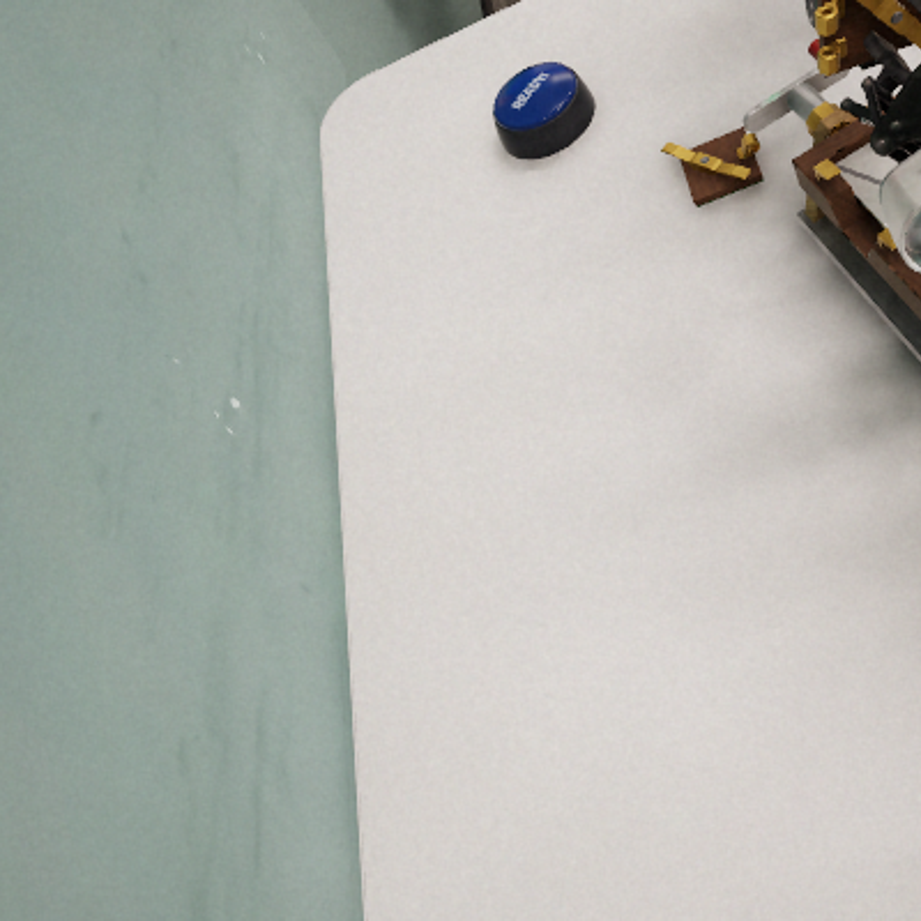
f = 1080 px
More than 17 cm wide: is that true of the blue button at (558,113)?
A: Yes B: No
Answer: B
